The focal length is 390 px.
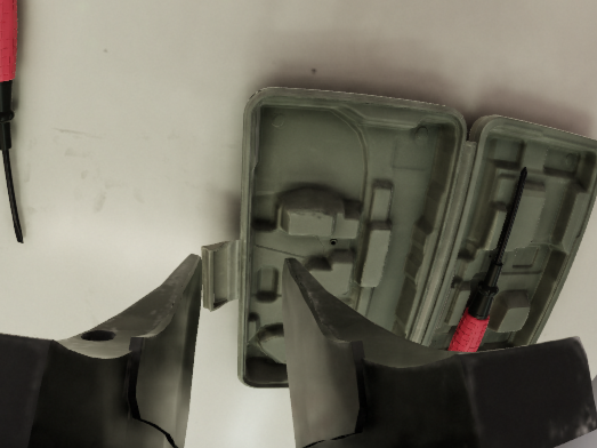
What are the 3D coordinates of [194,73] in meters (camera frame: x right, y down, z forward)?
(-0.053, -0.080, 0.189)

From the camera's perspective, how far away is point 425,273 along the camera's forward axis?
0.767 ft

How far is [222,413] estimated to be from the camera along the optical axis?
30.1cm

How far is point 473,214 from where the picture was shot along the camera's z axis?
0.783 feet

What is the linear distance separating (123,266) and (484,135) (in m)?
0.23

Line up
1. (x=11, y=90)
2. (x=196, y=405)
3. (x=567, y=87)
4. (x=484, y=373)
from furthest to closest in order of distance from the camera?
(x=196, y=405), (x=567, y=87), (x=11, y=90), (x=484, y=373)

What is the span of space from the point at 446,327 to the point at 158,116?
0.796ft

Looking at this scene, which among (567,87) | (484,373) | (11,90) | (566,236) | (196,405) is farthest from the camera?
(196,405)

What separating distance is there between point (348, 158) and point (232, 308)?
125 mm

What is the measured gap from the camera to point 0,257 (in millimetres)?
215

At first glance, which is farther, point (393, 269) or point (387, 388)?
point (393, 269)

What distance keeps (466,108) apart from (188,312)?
194mm

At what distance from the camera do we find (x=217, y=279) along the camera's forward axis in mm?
209

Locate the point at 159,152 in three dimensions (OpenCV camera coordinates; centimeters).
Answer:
(-7.7, -4.0, 20.4)

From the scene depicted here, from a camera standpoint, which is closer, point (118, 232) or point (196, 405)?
point (118, 232)

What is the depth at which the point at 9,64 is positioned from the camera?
0.16 meters

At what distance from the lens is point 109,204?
21.2 centimetres

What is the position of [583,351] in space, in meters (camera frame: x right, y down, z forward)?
(0.036, 0.015, 0.037)

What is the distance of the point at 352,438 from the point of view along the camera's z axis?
62 millimetres

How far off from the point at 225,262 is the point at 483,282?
0.568 feet

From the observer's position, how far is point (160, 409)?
0.228 feet

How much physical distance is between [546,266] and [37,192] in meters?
0.37
